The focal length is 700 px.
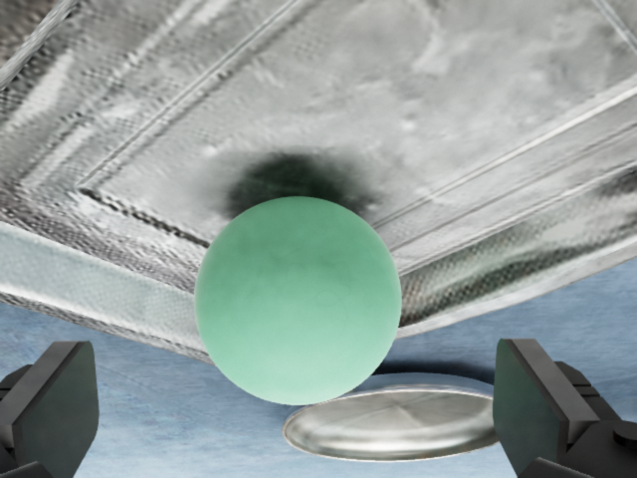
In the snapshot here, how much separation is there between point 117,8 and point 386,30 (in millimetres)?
62

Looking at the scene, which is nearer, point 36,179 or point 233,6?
point 233,6

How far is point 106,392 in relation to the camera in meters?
0.379

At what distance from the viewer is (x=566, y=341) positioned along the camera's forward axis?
0.329m

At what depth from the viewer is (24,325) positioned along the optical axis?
0.997 ft

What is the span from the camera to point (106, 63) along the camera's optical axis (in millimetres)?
172

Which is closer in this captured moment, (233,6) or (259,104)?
(233,6)

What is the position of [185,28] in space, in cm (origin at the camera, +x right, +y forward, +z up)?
(-3.1, 16.2, 4.9)

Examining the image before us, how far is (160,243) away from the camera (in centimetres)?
24.4

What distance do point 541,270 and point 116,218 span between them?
0.142 metres

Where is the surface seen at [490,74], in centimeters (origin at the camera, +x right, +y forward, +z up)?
(4.4, 17.8, 4.2)

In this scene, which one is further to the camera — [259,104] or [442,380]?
[442,380]

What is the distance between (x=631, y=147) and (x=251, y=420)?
293 millimetres

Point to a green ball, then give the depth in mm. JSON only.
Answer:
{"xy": [322, 318], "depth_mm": 185}

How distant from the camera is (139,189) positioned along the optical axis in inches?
8.56

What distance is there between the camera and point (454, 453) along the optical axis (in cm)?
44.3

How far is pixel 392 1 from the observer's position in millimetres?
158

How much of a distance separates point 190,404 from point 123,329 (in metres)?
0.149
